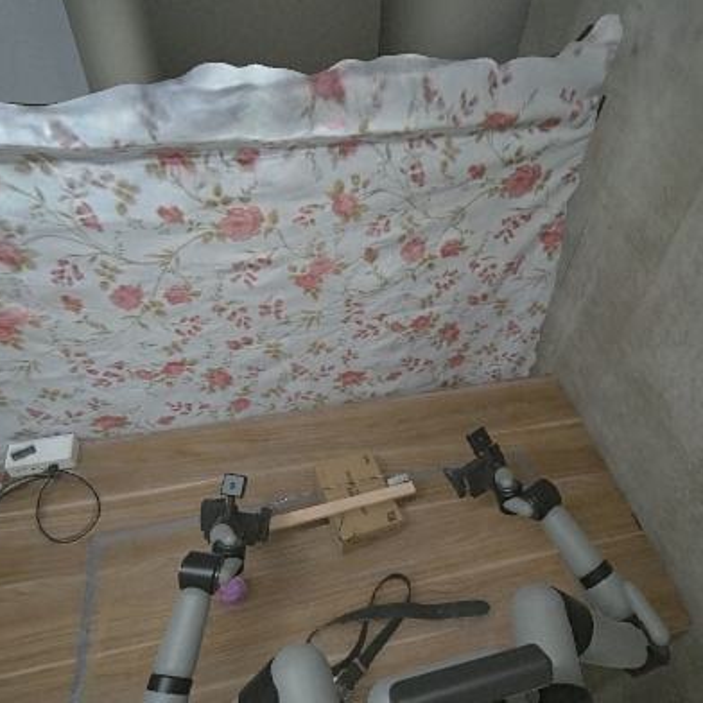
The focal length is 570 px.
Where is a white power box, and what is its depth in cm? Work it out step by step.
Location: (47, 459)
Edges: (38, 525), (65, 434)
Size in the image = sqrt((65 - 38)**2 + (525 - 434)**2) = 95 px
Actual size ~ 21.4 cm
Distance = focal length * actual size / size in the image = 570 * 21.4 / 95 = 128.4 cm
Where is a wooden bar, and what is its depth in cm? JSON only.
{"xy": [364, 501], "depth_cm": 129.6}
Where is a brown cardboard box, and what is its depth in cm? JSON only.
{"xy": [363, 520], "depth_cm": 127.9}
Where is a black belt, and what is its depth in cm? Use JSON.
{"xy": [352, 664], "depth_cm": 111.8}
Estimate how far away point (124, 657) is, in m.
1.109
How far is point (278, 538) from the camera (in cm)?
130.1
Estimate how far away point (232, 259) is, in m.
1.150
